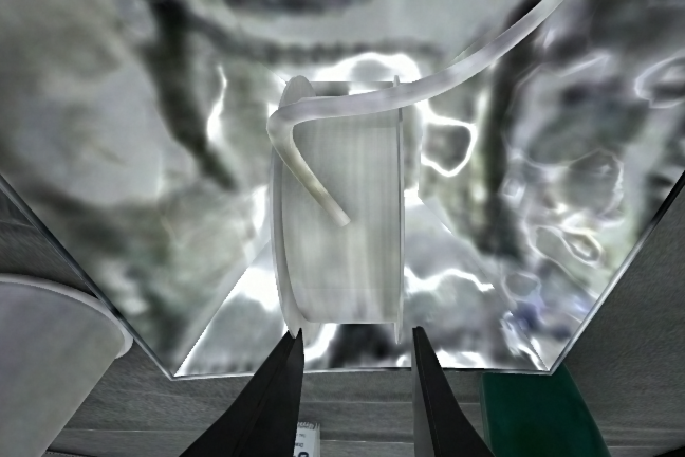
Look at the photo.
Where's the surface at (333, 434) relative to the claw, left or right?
left
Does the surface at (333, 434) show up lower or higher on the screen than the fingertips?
lower
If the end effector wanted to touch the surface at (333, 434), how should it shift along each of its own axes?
left: 2 in, down: 10 in, forward: 8 in
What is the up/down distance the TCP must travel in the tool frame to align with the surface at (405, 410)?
down: 8 in
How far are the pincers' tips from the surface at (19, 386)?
7 in
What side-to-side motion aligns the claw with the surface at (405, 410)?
right: 1 in
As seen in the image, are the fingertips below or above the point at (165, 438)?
above
